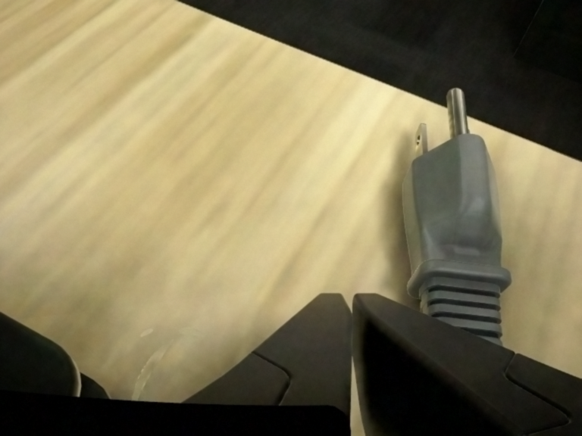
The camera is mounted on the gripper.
**how far between the spot at <381, 381> and the gray plug near <467, 249>**
about 0.06 m

**Distance from camera to the gray plug near <467, 249>: does it exceed 0.054 m? (yes/no)**
yes

**From the camera's viewpoint, is the spot at <502, 260> closer in than the spot at <309, 29>? (yes/no)**
yes

